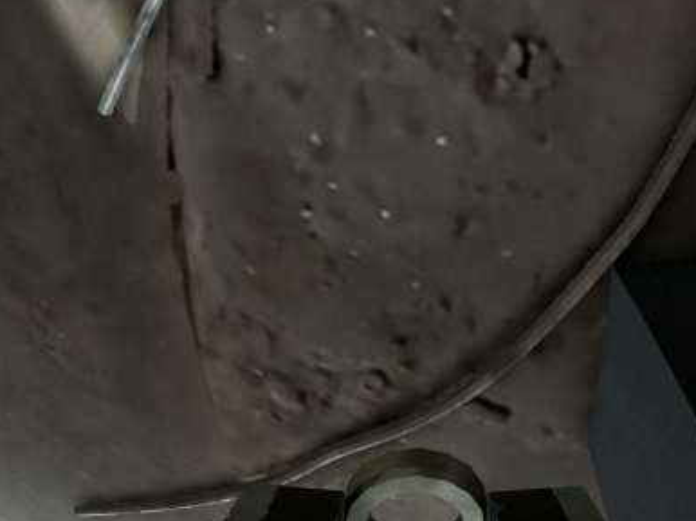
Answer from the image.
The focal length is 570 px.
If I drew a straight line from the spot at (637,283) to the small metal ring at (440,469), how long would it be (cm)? The Euclidean distance from the spot at (637,283) to the small metal ring at (440,469) measures 23.6 centimetres.
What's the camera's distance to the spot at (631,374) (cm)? The depth of the spot at (631,374) is 25.9 centimetres.
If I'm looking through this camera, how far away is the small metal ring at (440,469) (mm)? The range from the camera to the small metal ring at (440,469) is 78 millimetres.
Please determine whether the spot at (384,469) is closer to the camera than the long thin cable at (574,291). Yes
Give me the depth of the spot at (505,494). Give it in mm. Relative to the camera, the spot at (505,494) sits at a depth of 76 millimetres.
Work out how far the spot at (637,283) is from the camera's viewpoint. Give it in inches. The spot at (637,283) is at a depth of 10.6 inches.
